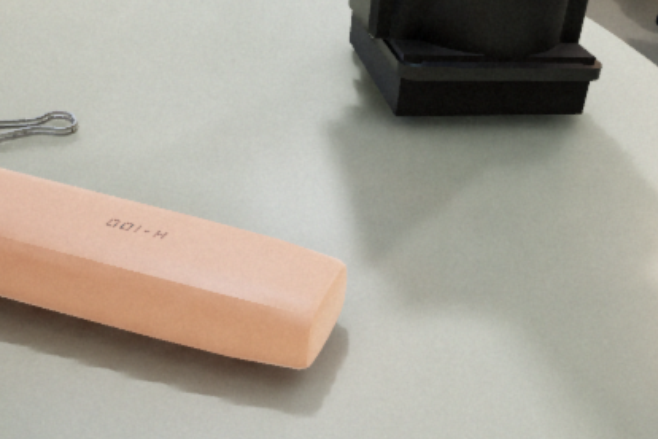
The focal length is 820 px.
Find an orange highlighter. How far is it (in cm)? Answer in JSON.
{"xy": [15, 255], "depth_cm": 13.9}
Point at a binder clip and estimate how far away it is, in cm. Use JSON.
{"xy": [32, 124], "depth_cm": 20.1}
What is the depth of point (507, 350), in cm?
15.7
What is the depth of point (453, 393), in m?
0.144
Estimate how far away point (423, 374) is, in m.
0.147
